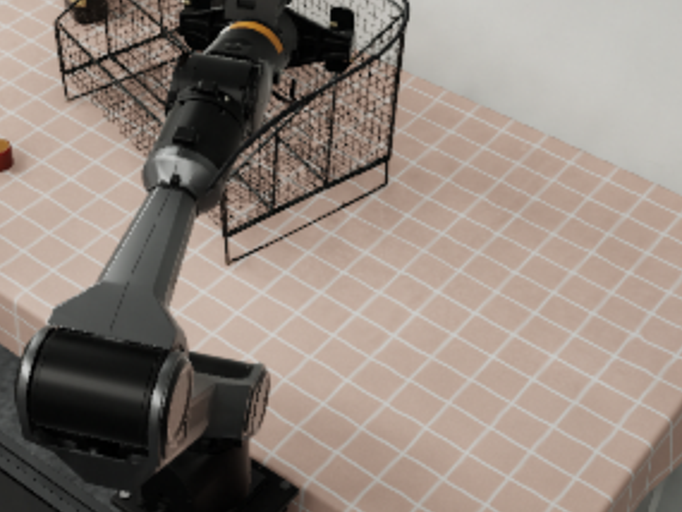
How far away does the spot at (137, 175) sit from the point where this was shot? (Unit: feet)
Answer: 5.0 feet
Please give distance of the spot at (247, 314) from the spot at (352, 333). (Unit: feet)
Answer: 0.4 feet
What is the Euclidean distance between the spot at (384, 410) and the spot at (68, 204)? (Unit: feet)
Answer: 1.4 feet
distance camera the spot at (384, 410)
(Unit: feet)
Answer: 4.2 feet
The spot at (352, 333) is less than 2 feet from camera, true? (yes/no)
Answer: No
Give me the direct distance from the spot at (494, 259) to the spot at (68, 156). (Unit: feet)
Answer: 1.6 feet
